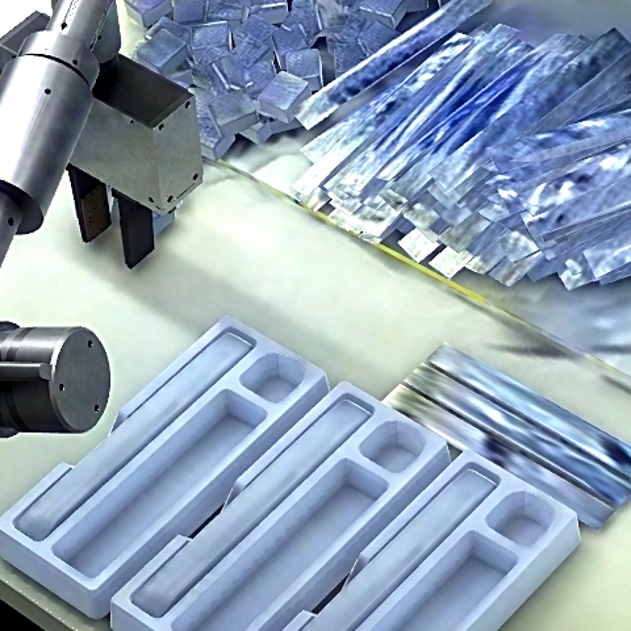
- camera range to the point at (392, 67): 1.99 m
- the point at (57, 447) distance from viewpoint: 1.81 m
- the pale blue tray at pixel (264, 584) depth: 1.72 m
